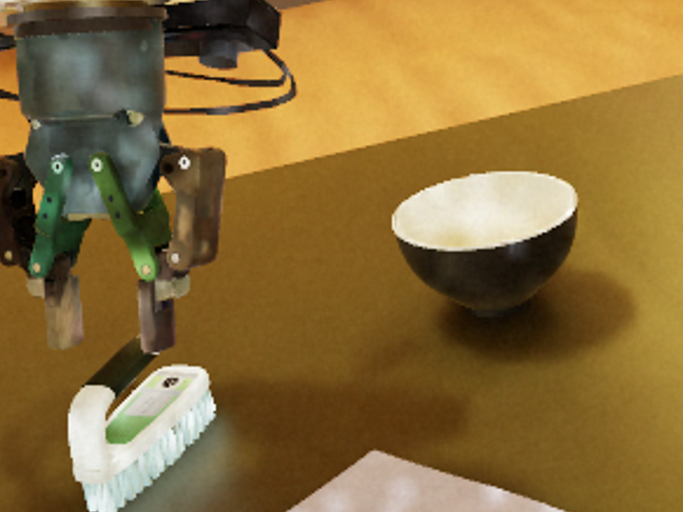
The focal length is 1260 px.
<question>In the actual world, the white scrub brush at (146,416) is how far from the bowl at (447,228)? (Unit: centimeters) A rough figure will do.</question>
<answer>About 25 centimetres.</answer>
<question>Please tell me the depth of the white scrub brush at (146,416) as seen from the camera. (Unit: centimeters) A rough figure will do.</question>
<answer>About 69 centimetres.</answer>
<question>Distance between point (123,191) and point (397,142) please
(Unit: centimeters) A rough figure will do.</question>
<answer>About 52 centimetres.</answer>
<question>If I'm looking through this camera, how far away is the bowl at (447,228)? (Unit: centimeters) A rough figure will do.</question>
<answer>About 83 centimetres.</answer>
<question>Checking: how far is point (397,142) from my camera right now? (Unit: centimeters) A rough figure will do.</question>
<answer>About 111 centimetres.</answer>
<question>For this image, determine the depth of point (308,238). (Unit: centimeters) A rough figure will do.</question>
<answer>About 95 centimetres.</answer>
